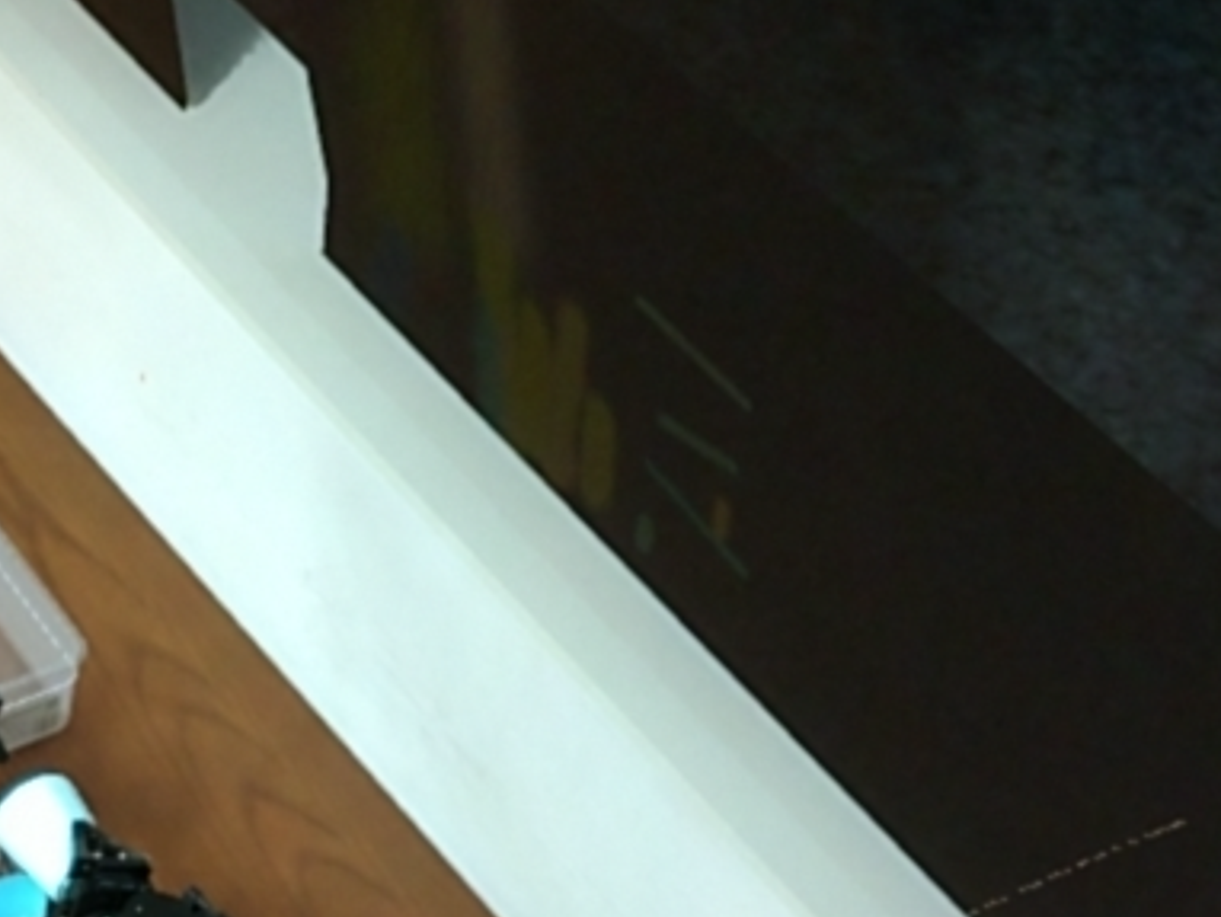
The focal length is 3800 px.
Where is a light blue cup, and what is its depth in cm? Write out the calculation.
Location: (33, 806)
Edges: (22, 867), (83, 806)
Apparent span = √((83 − 22)² + (867 − 806)²) = 86 px
Actual span ≈ 6.8 cm
Depth = focal length × actual span ÷ apparent span = 3800 × 6.8 ÷ 86 = 300.5 cm
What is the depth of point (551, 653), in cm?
310.3
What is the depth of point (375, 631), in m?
3.344
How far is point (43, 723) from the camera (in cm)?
340.9
